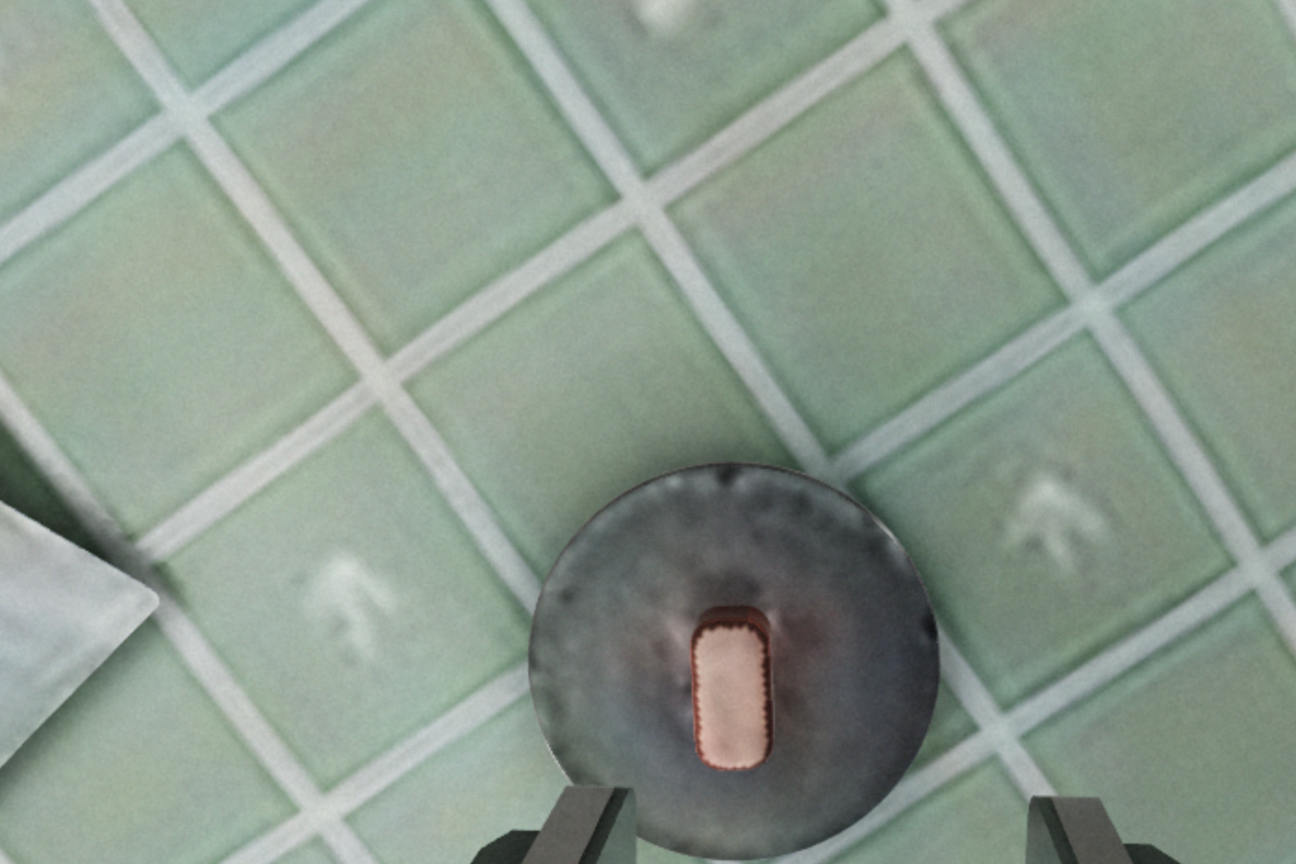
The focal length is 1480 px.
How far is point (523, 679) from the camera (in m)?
0.236
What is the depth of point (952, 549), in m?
0.233
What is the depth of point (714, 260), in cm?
22.4
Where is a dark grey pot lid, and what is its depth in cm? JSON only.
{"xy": [709, 683], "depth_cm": 20.6}
